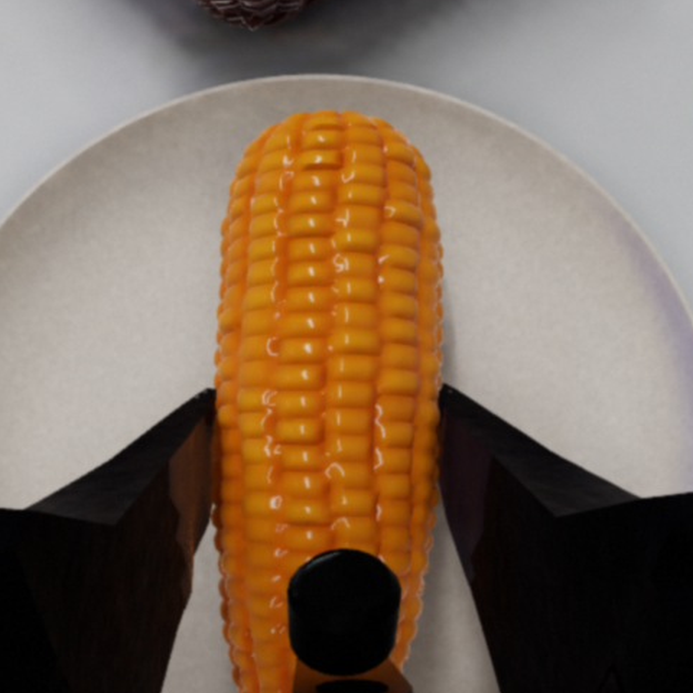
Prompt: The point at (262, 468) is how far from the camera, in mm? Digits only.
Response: 114

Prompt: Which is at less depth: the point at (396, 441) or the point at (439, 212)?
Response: point at (396, 441)

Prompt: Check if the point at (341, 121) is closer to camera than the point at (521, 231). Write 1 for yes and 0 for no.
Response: 1

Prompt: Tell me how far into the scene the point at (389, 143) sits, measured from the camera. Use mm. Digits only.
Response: 128

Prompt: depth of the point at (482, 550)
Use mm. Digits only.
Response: 110

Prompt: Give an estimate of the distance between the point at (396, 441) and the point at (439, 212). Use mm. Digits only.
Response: 86

